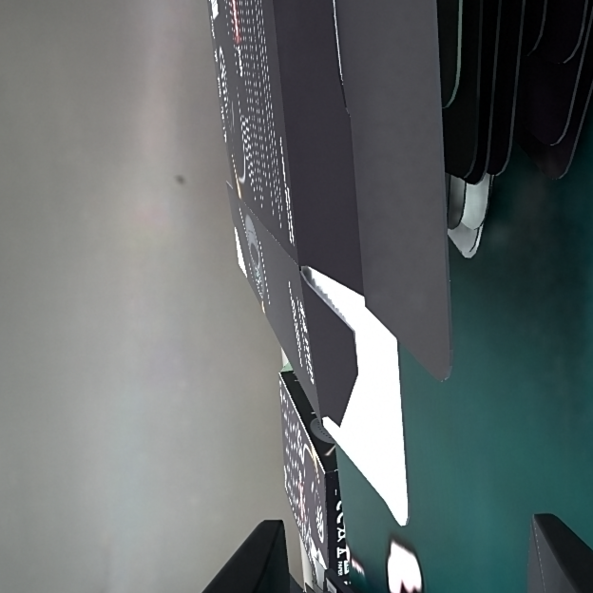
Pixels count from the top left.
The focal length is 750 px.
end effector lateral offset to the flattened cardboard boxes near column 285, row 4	Left by 22 millimeters
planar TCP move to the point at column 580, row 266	Right by 31 millimeters, up by 26 millimeters
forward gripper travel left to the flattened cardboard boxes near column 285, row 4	74 millimeters
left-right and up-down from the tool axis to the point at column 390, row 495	Left by 2 millimeters, down by 15 millimeters
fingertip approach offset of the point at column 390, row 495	29 millimeters
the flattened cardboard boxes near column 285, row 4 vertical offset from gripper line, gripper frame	Up by 67 millimeters
